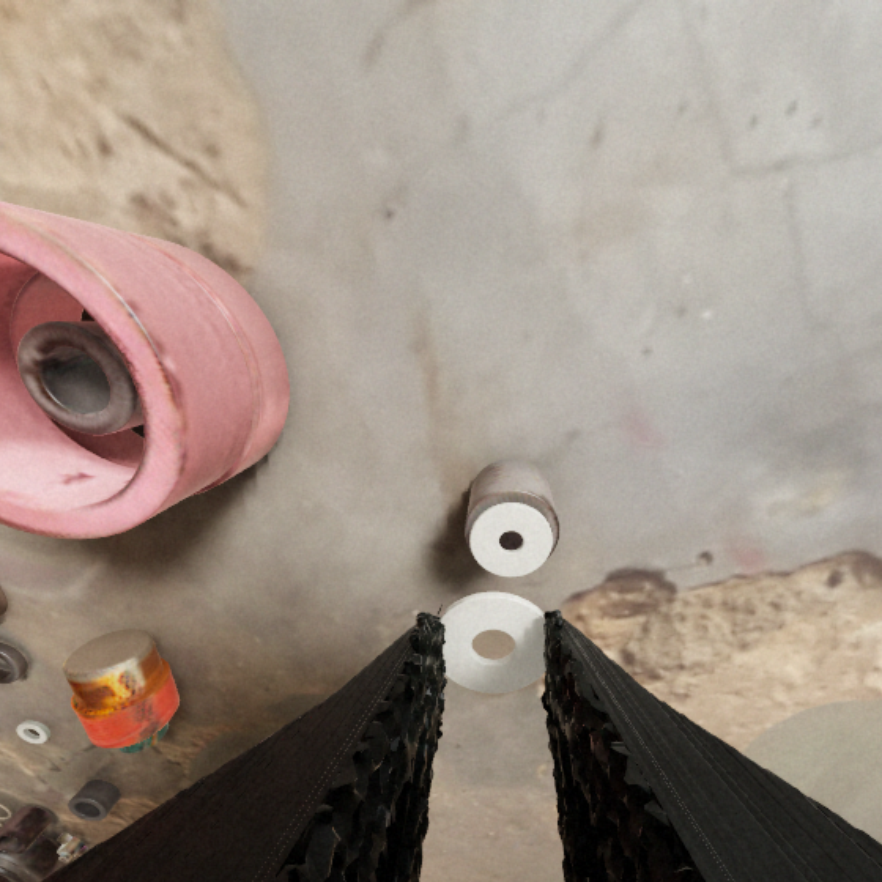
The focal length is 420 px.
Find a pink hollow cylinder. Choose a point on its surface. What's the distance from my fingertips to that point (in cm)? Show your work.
Where the fingertips would meet: pixel (493, 644), depth ~ 8.9 cm
Pink hollow cylinder: pixel (137, 314), depth ~ 8.2 cm
Forward = object depth - fingertip depth = 8.2 - 8.9 = -0.7 cm
Right of the fingertips ~ -6.9 cm
Down from the fingertips ~ -6.6 cm
Total distance = sqrt(forward**2 + right**2 + down**2) = sqrt((-0.7)**2 + (-6.9)**2 + (-6.6)**2) = 9.6 cm
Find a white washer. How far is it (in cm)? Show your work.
Position in the image: (528, 627)
Edges: (446, 644), (544, 641)
Size in pixels = sqrt((544 - 446)**2 + (644 - 641)**2) = 98 px
Real size ~ 2.0 cm
Depth = focal length * real size / size in pixels = 420 * 2.0 / 98 = 8.6 cm
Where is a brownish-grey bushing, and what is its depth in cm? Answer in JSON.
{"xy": [490, 492], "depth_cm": 11.9}
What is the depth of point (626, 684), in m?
0.055
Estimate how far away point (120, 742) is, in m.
0.163
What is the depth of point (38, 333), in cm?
10.3
